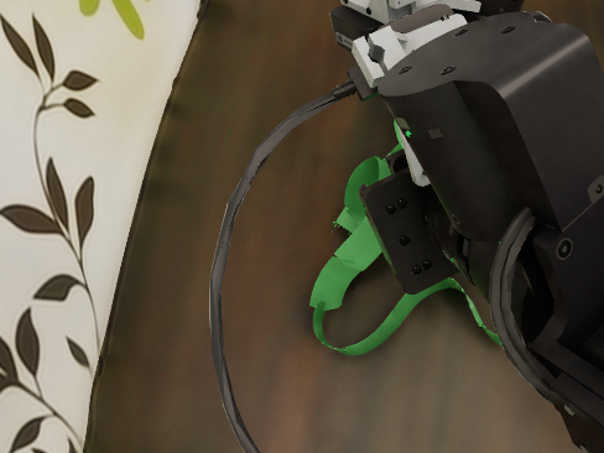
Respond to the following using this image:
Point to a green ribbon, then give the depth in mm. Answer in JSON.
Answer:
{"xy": [362, 250], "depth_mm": 360}

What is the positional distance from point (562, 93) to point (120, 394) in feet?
1.172

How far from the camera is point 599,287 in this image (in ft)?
0.546

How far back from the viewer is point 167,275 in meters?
0.427

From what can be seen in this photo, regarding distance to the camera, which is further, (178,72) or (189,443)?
(178,72)

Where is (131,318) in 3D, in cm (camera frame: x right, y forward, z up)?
(-12.8, 41.8, -6.7)

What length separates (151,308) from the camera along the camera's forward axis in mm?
418

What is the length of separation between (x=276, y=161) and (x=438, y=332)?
0.182 metres

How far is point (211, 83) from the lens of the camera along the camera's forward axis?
503 millimetres

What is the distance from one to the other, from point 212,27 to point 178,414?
35.7 centimetres

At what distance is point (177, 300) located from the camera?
1.367ft

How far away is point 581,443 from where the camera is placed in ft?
0.522

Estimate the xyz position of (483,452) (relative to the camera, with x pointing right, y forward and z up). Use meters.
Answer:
(0.112, 0.326, -0.137)

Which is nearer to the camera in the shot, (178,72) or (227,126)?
(227,126)

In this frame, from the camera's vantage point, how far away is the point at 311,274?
0.403m

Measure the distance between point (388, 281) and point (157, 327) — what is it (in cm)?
16.9

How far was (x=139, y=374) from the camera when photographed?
39.8 cm

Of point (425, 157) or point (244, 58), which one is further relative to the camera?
point (244, 58)
